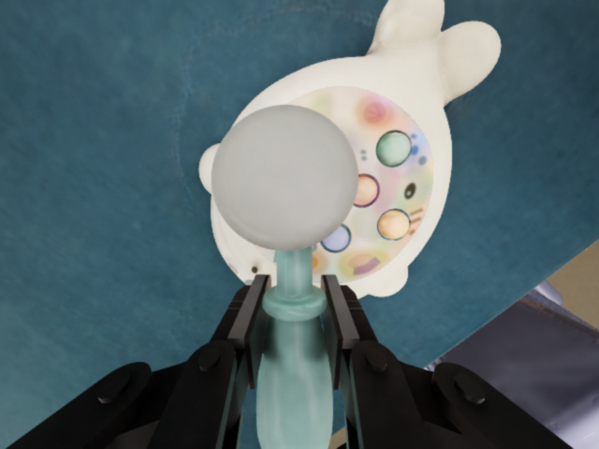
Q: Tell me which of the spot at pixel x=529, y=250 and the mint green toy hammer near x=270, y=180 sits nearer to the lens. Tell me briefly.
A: It's the mint green toy hammer near x=270, y=180.
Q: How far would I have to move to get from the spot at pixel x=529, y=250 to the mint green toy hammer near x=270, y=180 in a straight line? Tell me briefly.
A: It's about 28.7cm.
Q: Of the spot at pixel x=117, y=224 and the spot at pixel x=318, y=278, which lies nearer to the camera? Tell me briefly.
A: The spot at pixel x=318, y=278 is the nearer one.
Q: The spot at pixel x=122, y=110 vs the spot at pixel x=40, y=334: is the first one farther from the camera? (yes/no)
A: no
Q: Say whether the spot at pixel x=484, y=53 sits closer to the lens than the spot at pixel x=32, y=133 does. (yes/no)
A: yes
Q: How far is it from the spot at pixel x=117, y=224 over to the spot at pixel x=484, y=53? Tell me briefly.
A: Best guess: 34.3cm.
